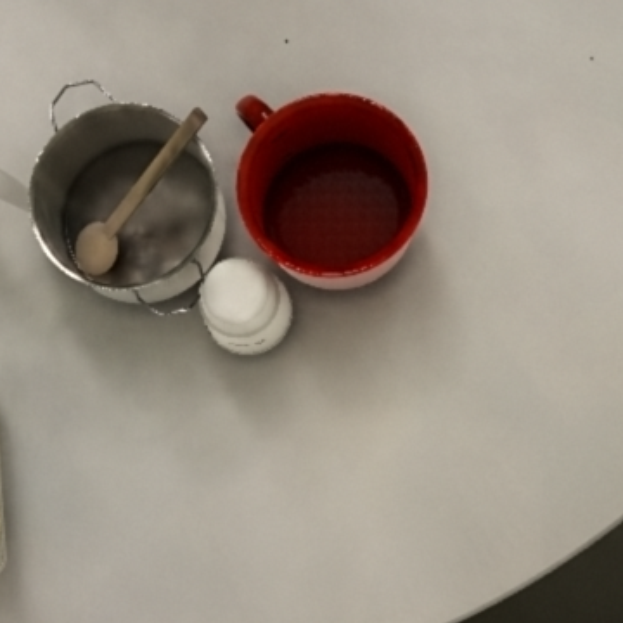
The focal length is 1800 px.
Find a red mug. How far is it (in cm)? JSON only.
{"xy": [295, 191], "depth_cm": 94.1}
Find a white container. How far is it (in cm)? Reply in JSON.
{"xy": [244, 305], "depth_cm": 86.5}
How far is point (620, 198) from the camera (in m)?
0.92
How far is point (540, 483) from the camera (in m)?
0.90
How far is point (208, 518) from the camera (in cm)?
92.1
